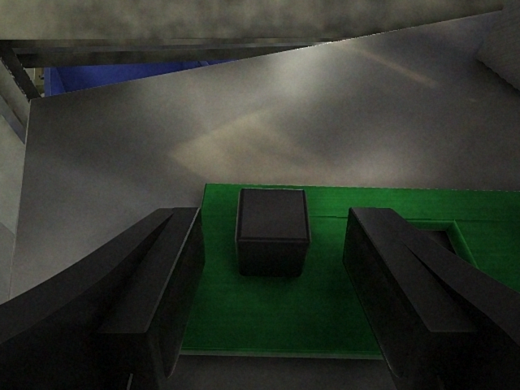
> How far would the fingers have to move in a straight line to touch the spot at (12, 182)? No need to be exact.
It measures 21 cm.
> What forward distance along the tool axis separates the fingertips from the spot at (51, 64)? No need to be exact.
That'd be 16 cm.
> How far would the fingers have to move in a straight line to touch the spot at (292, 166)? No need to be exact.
My estimate: 6 cm.
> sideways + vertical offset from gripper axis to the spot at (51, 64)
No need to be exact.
Shift 16 cm to the left and 5 cm up.
